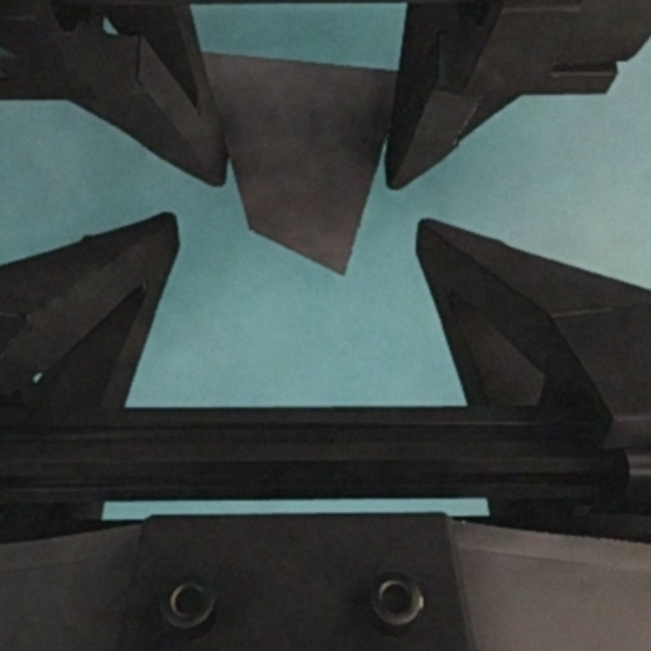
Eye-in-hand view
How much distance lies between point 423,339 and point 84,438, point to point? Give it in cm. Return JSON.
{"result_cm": 16.6}
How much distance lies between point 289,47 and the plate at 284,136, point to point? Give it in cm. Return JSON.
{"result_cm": 9.1}
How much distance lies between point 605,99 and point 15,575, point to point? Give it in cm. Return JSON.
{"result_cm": 25.7}
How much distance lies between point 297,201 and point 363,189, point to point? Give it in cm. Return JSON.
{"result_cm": 1.8}
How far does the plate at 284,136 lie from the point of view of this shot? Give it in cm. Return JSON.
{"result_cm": 17.3}
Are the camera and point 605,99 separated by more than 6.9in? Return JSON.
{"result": true}
